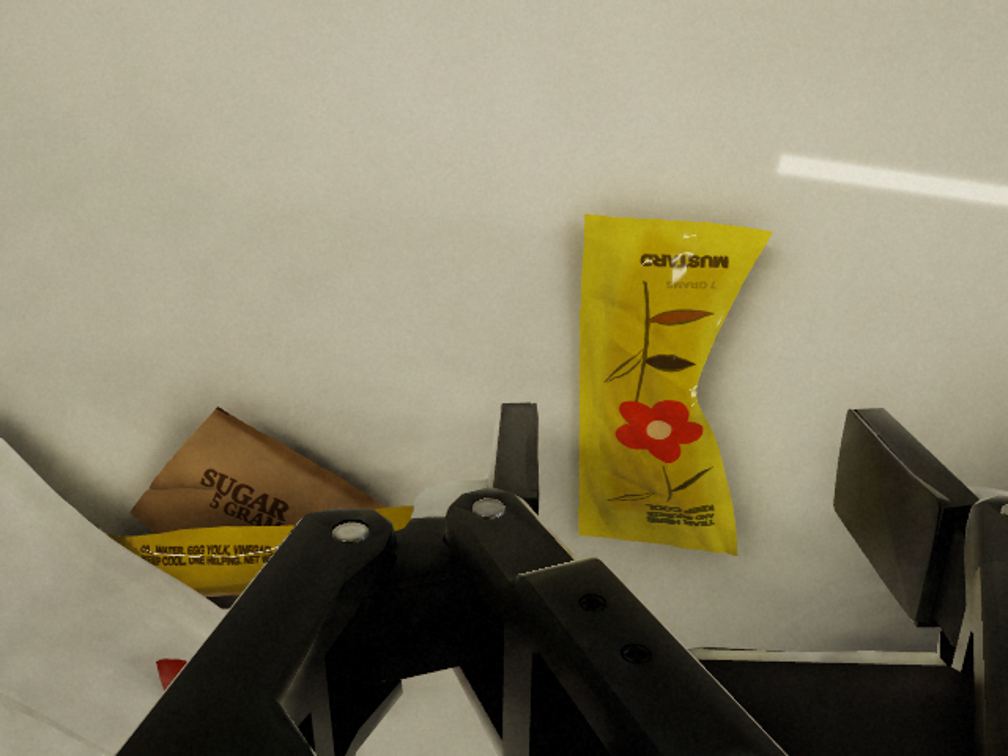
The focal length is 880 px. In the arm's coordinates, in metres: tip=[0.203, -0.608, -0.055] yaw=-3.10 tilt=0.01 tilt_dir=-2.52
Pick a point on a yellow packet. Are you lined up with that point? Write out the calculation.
Yellow packet: pixel (673, 293)
Where the gripper would land: (666, 399)
Offset right in the picture ≈ 0.001 m
Offset up in the picture ≈ 0.022 m
Picture right, in the arm's axes = (cos(yaw), sin(yaw)) = (cos(-3.10), sin(-3.10)) = (-0.999, -0.042)
Picture up, in the arm's axes = (-sin(yaw), cos(yaw)) = (0.042, -0.999)
Move = offset right × picture right + offset up × picture up = 0.001 × (-0.999, -0.042) + 0.022 × (0.042, -0.999) = (0.000, -0.022) m
Goal = tip + move = (0.203, -0.608) + (0.000, -0.022) = (0.203, -0.630) m
Distance to move = √(0.000² + (-0.022)²) = 0.022 m
Lined up (within 0.02 m)? 0.022 ≥ 0.02, so no
